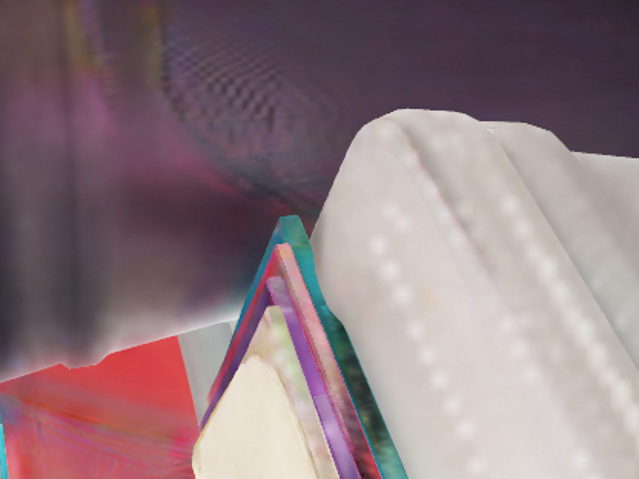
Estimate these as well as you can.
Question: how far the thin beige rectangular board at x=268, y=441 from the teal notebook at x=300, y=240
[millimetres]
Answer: 106

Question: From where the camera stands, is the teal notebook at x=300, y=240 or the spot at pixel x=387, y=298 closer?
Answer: spot at pixel x=387, y=298

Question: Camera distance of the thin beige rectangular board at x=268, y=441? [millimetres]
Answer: 406

